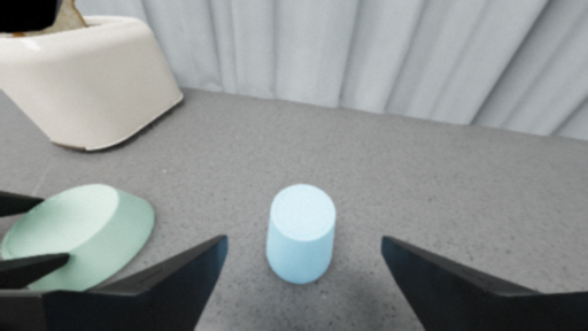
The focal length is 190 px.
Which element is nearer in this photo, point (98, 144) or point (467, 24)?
point (98, 144)

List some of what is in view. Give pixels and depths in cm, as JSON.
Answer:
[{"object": "blue cup", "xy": [295, 215], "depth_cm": 15.7}, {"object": "cream toaster", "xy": [80, 92], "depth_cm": 26.7}]

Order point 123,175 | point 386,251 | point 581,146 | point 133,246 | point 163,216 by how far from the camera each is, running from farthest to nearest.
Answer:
1. point 581,146
2. point 123,175
3. point 163,216
4. point 133,246
5. point 386,251

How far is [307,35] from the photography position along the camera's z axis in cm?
39.0

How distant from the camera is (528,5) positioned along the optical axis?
11.75 inches

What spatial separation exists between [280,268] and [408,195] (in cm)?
20.9

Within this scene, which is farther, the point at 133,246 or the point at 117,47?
the point at 117,47

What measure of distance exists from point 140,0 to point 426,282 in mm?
668

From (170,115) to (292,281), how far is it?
0.42 meters

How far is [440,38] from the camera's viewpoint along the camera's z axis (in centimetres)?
35.0

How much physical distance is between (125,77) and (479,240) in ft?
1.88

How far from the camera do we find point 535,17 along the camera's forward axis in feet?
1.01

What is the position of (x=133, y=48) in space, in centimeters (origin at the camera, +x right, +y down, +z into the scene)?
(-27.9, -20.3, 32.5)

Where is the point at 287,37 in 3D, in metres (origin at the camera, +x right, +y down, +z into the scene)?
(-0.014, -0.276, 0.403)

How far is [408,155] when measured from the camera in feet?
1.10

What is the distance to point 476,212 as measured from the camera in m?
0.26

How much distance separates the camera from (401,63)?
38.2 centimetres

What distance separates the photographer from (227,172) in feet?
0.97
